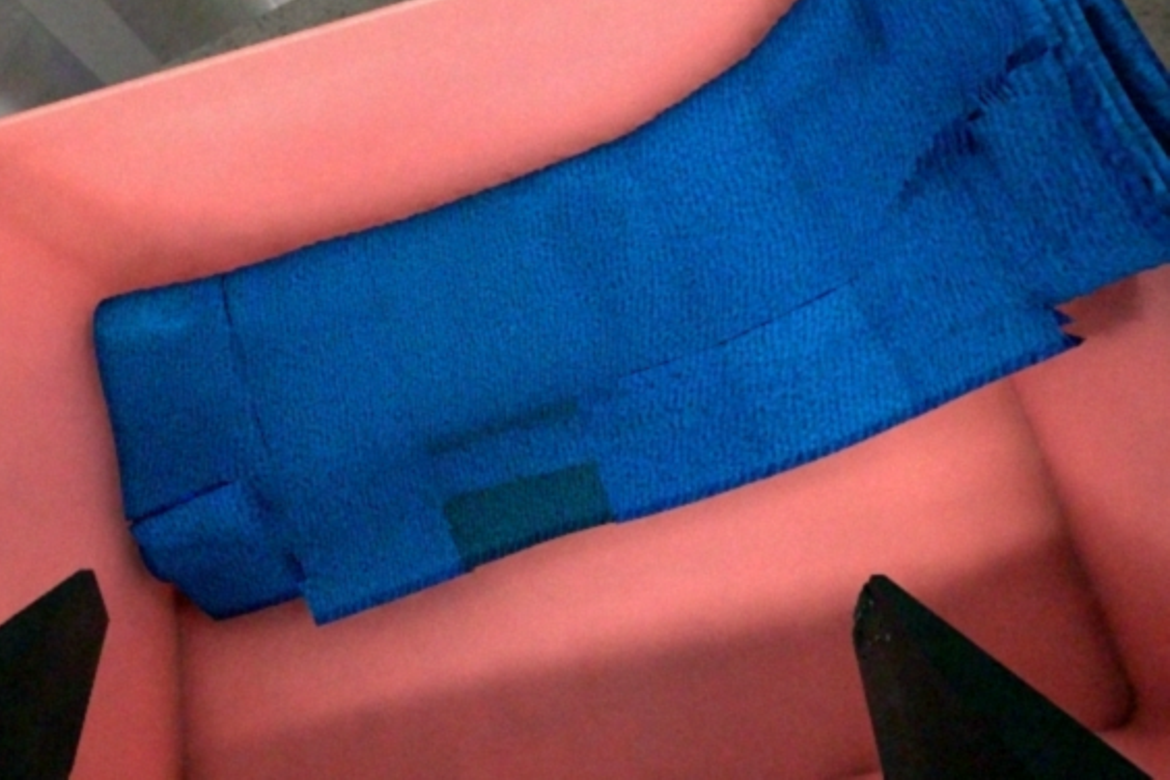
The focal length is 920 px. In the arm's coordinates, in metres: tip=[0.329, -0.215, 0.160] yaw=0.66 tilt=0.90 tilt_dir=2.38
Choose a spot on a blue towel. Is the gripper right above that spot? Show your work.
Blue towel: at (749, 233)
Going straight down, the gripper lands at: (612, 652)
Error right in the picture: about 0.051 m
Error up in the picture: about 0.121 m
Picture right, in the arm's axes = (cos(yaw), sin(yaw)) = (cos(0.66), sin(0.66)) = (0.790, 0.613)
Picture up, in the arm's axes = (-sin(yaw), cos(yaw)) = (-0.613, 0.790)
Move = error right * picture right + error up * picture up = 0.051 * (0.790, 0.613) + 0.121 * (-0.613, 0.790) = (-0.034, 0.127) m
New position = tip + move = (0.329, -0.215) + (-0.034, 0.127) = (0.295, -0.088) m
Distance to move = sqrt((-0.034)^2 + 0.127^2) = 0.131 m
Lined up (within 0.02 m)? 0.131 >= 0.02, so no
